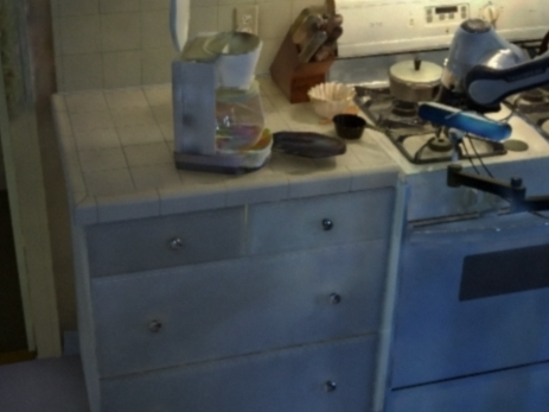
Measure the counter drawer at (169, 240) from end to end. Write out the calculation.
Real size ≈ 37.5 cm
Endpoints: (88, 251), (245, 230)
Size in pixels = √((245 − 88)² + (251 − 230)²) = 158 px
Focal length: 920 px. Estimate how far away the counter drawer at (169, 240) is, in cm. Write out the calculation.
Distance = focal length × real size / size in pixels = 920 × 37.5 / 158 = 218.4 cm
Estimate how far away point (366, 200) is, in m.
2.257
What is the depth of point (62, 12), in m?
2.456
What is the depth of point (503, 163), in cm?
227.0
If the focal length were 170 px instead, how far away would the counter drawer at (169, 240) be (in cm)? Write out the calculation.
Distance = focal length × real size / size in pixels = 170 × 37.5 / 158 = 40.3 cm
